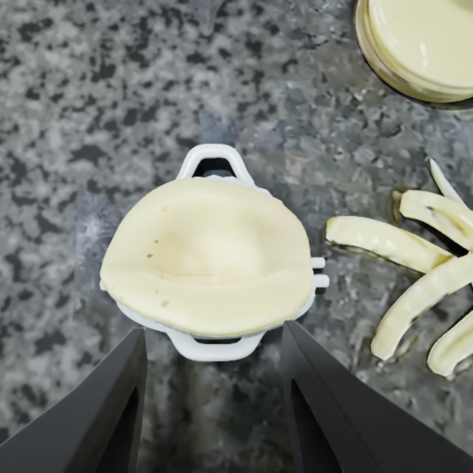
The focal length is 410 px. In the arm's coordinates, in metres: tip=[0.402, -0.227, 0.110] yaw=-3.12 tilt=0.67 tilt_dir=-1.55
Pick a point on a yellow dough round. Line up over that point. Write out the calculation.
Yellow dough round: pixel (259, 258)
Spot straight below the gripper: (213, 335)
Gap right in the image ≈ 0.019 m
Gap up in the image ≈ 0.029 m
Image right, in the arm's axes = (cos(yaw), sin(yaw)) = (cos(-3.12), sin(-3.12)) = (-1.000, -0.022)
Image up, in the arm's axes = (-sin(yaw), cos(yaw)) = (0.022, -1.000)
Move = gap right × image right + gap up × image up = 0.019 × (-1.000, -0.022) + 0.029 × (0.022, -1.000) = (-0.018, -0.029) m
Target = tip + move = (0.402, -0.227) + (-0.018, -0.029) = (0.384, -0.256) m
Length of the move = √((-0.018)² + (-0.029)²) = 0.034 m
Lined up to begin with (within 0.02 m)? 0.034 ≥ 0.02, so no
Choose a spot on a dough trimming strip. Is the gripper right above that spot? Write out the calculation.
Dough trimming strip: pixel (450, 215)
Spot straight below the gripper: (213, 335)
Gap right in the image ≈ 0.098 m
Gap up in the image ≈ 0.045 m
Image right, in the arm's axes = (cos(yaw), sin(yaw)) = (cos(-3.12), sin(-3.12)) = (-1.000, -0.022)
Image up, in the arm's axes = (-sin(yaw), cos(yaw)) = (0.022, -1.000)
Move = gap right × image right + gap up × image up = 0.098 × (-1.000, -0.022) + 0.045 × (0.022, -1.000) = (-0.097, -0.047) m
Target = tip + move = (0.402, -0.227) + (-0.097, -0.047) = (0.305, -0.274) m
Length of the move = √((-0.097)² + (-0.047)²) = 0.108 m
Lined up (within 0.02 m)? 0.108 ≥ 0.02, so no
